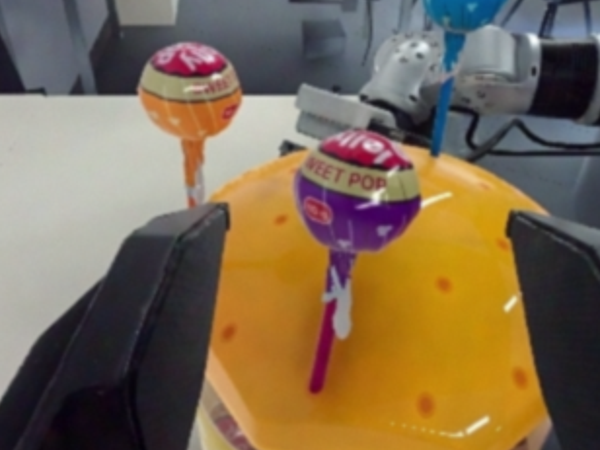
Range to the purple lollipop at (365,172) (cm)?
10.4cm

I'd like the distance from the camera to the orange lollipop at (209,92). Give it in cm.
14.2cm

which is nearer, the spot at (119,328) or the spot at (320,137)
the spot at (119,328)

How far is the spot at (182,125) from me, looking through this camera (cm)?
14.5cm

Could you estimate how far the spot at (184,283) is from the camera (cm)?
7.6cm

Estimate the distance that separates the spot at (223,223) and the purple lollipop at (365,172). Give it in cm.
2.8cm

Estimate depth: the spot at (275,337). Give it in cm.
15.9cm

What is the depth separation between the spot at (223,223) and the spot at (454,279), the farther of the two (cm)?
5.9cm

